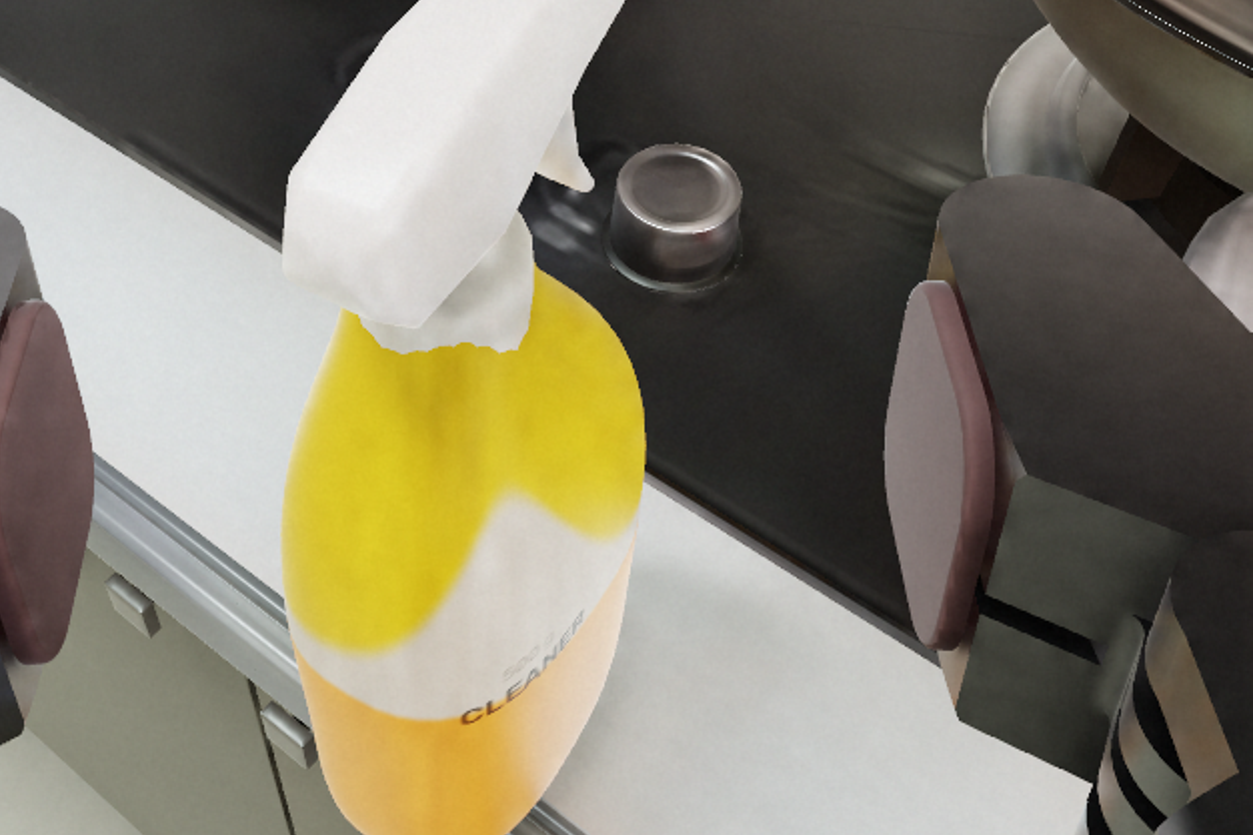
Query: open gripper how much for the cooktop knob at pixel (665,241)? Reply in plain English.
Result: The breadth of the cooktop knob at pixel (665,241) is about 41 mm.
